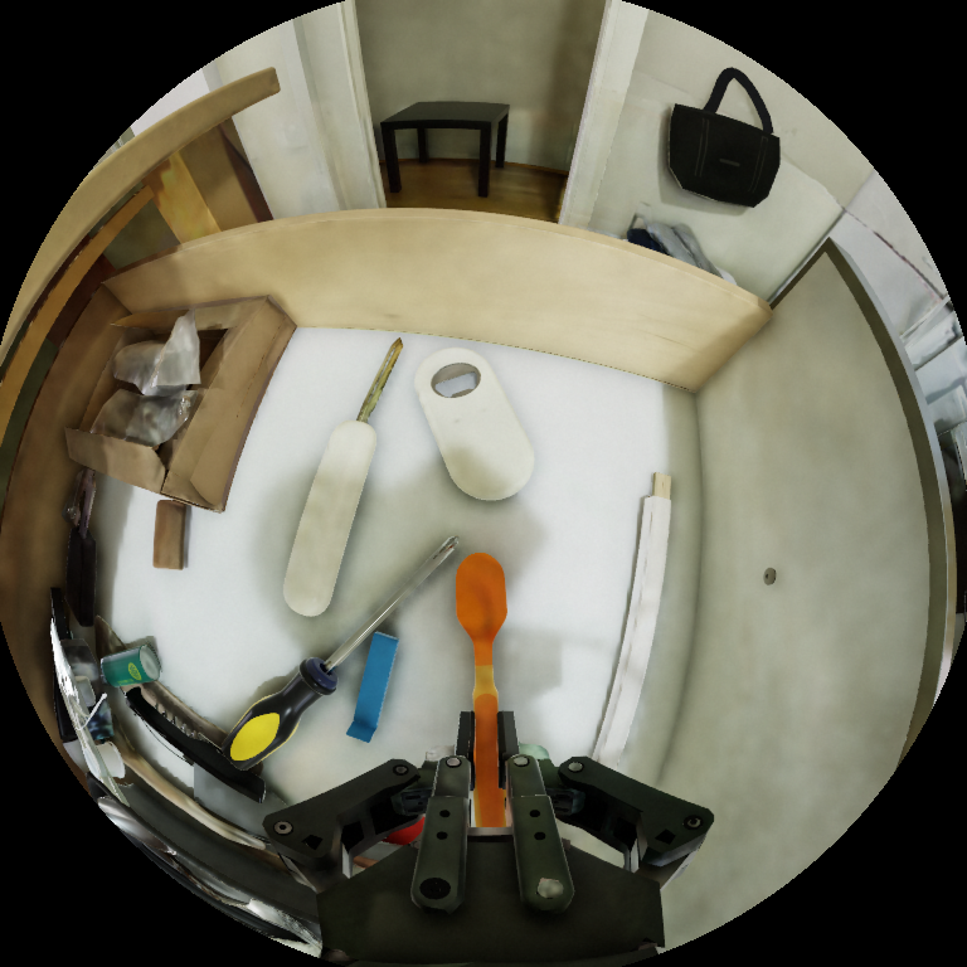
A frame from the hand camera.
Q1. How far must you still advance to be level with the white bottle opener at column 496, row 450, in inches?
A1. The forward distance from the fingertips along the tool axis to the white bottle opener at column 496, row 450 is 1.6 inches.

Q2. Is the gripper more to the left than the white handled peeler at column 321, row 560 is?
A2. Nope

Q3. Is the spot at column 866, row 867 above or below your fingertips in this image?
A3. In the image, the spot at column 866, row 867 is below the fingertips.

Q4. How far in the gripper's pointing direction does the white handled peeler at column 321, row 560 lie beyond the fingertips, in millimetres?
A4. The fingertips would draw even with the white handled peeler at column 321, row 560 after a forward move of 18 millimetres.

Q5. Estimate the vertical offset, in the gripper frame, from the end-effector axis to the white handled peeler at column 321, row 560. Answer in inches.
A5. The TCP, moving up or down in the end effector's frame to center on the white handled peeler at column 321, row 560, needs to go 3.1 inches up.

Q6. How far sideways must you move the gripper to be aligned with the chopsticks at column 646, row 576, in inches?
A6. The TCP must translate sideways to align with the chopsticks at column 646, row 576, by 3.6 inches right.

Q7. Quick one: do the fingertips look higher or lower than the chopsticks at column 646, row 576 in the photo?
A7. The fingertips are lower in the photo.

